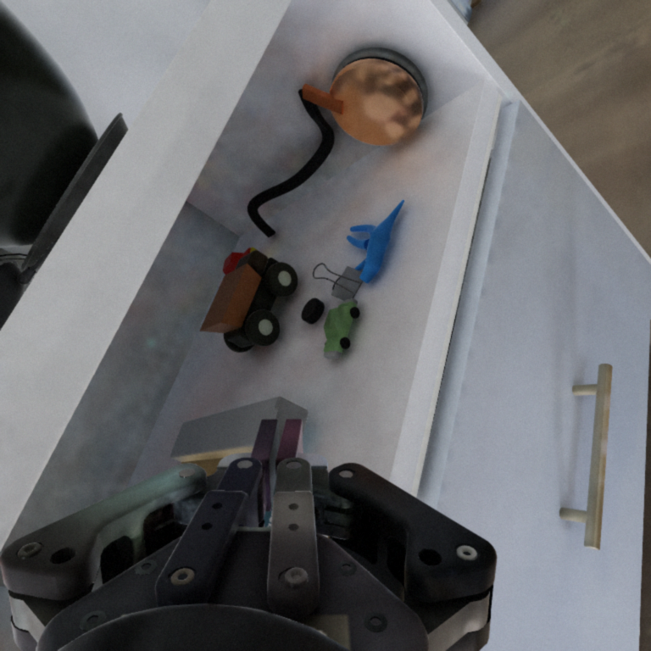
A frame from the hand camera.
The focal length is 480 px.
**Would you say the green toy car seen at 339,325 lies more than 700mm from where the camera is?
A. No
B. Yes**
A

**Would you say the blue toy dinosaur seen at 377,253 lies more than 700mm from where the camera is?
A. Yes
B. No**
B

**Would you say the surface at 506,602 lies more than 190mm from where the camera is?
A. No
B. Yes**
B

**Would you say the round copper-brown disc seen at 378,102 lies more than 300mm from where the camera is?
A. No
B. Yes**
B

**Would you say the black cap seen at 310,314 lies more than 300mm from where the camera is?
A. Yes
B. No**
A

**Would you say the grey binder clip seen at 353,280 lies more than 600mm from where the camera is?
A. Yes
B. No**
B

